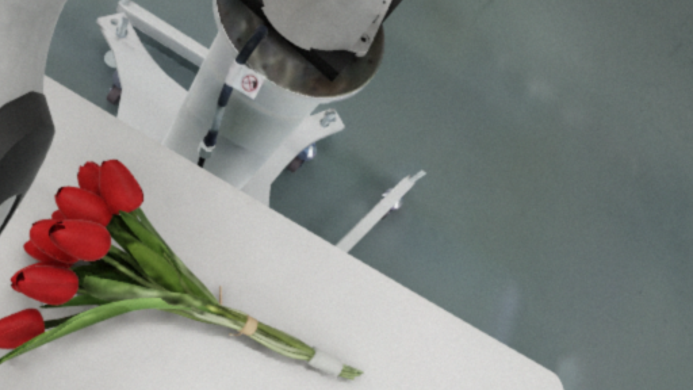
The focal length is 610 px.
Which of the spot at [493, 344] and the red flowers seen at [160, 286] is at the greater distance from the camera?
the spot at [493, 344]
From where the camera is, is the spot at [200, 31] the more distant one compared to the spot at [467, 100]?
no
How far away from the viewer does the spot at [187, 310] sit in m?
approx. 0.59 m
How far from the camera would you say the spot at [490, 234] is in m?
approx. 1.82 m
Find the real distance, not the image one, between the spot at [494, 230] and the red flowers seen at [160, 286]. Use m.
approx. 1.40 m
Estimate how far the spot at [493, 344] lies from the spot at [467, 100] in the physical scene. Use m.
approx. 1.29 m
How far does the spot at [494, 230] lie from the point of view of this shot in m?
approx. 1.83 m
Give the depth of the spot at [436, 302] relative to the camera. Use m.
approx. 1.66 m
